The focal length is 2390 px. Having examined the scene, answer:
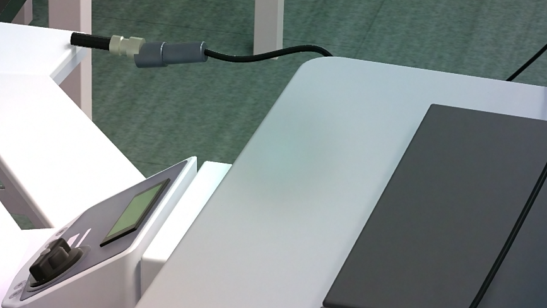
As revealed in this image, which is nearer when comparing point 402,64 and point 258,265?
point 258,265

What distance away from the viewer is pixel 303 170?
5.839 feet

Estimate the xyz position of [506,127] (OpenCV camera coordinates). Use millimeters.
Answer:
(176, -20, 1811)

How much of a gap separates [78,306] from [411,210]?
0.25 meters

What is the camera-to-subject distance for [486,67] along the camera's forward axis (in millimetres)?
3869

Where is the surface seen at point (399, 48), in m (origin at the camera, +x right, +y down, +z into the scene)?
(0.207, -0.173, 3.927)

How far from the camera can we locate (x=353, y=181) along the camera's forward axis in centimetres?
176.6

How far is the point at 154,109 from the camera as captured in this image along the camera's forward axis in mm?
3690

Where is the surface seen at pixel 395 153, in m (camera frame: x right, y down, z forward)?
(0.092, -0.001, 1.809)

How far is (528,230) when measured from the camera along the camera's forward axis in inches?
65.57

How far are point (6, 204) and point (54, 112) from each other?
8.7cm

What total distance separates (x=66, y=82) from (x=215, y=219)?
1095 millimetres

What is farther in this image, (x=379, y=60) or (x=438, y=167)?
(x=379, y=60)

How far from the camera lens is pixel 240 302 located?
5.265ft

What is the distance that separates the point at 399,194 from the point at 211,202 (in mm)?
136

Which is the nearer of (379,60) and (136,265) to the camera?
(136,265)

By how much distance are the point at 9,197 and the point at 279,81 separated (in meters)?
1.82

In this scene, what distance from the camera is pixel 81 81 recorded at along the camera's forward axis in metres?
2.77

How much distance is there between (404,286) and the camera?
1592 millimetres

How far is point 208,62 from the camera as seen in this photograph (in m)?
3.85

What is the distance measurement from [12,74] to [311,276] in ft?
1.62

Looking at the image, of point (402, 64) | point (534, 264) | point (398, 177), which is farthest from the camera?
point (402, 64)

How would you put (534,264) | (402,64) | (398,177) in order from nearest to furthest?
(534,264)
(398,177)
(402,64)
